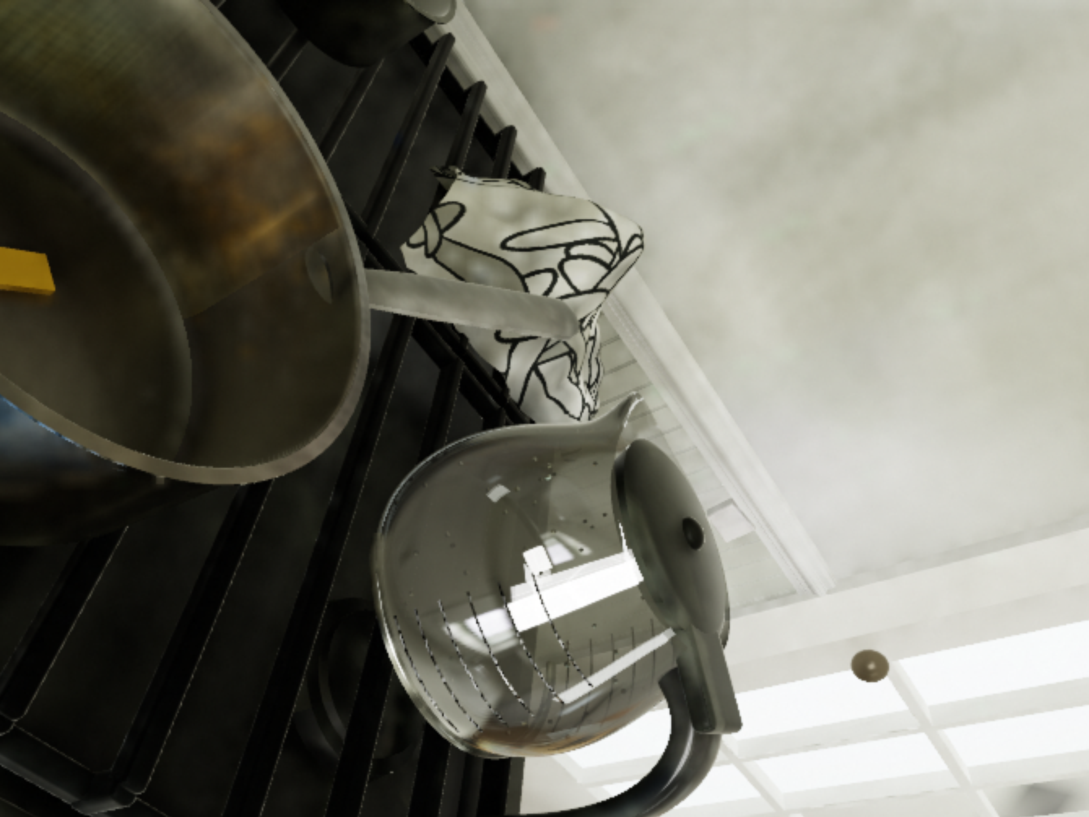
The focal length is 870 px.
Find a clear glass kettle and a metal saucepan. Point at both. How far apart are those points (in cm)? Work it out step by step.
Clear glass kettle: pixel (572, 608), depth ≈ 35.3 cm
Metal saucepan: pixel (143, 363), depth ≈ 35.0 cm
Gap across the image ≈ 19.9 cm
Depth gap = 35.3 - 35.0 = 0.3 cm
Total distance = sqrt(gap across the image^2 + depth gap^2) = sqrt(19.9^2 + 0.3^2) = 19.9 cm
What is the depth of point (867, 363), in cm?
103.0
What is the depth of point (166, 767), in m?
0.344
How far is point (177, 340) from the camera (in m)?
0.368
